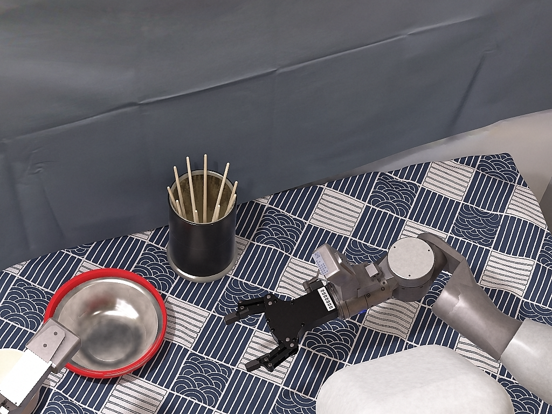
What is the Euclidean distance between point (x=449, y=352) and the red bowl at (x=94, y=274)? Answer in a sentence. I get 2.8ft.
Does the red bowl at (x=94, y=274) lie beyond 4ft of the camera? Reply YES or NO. YES
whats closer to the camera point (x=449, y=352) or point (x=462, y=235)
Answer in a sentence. Point (x=449, y=352) sits closer.
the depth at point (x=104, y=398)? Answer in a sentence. The camera is 5.2ft from point (x=104, y=398).
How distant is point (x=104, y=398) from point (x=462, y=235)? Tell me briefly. Around 2.2ft, point to point.
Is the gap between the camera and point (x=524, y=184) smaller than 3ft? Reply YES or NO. NO
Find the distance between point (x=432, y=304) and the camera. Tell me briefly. Around 5.6ft.
